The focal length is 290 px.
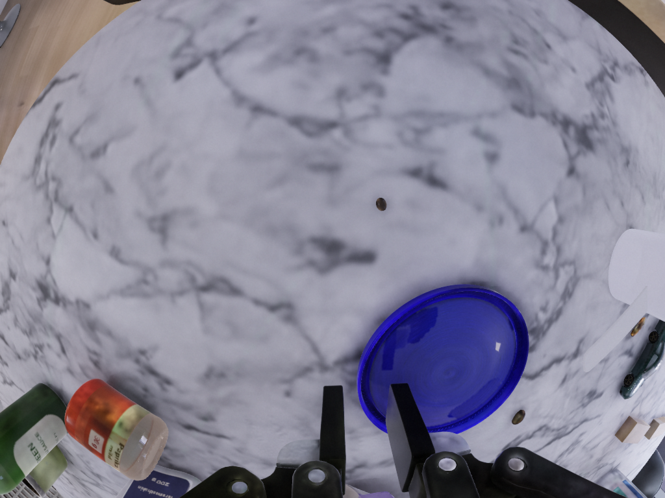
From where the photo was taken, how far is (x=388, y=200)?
0.359 ft

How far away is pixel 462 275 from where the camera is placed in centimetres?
11.5

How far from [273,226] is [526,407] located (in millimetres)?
179

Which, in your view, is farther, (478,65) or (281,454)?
(478,65)

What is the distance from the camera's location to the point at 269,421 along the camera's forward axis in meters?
0.129

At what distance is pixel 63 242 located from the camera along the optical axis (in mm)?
113

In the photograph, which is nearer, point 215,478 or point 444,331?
point 215,478

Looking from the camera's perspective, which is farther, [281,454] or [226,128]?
[226,128]

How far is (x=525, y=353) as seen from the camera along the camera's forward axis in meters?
0.115

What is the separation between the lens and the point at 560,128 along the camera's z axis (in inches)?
4.00

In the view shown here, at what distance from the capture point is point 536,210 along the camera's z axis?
109 mm

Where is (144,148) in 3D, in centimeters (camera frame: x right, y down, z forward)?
(-8.5, -4.6, 10.5)

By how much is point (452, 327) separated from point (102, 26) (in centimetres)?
159.1

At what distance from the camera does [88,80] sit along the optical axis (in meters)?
0.097

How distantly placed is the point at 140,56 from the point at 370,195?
132 millimetres

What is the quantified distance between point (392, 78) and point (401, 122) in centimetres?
2.0

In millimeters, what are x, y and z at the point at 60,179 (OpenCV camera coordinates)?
(-153, -39, 107)

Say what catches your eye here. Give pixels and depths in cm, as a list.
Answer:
- white translucent utensil [644,281]: 8.4 cm
- small jar [124,425]: 10.1 cm
- dark green toy car [628,383]: 12.3 cm
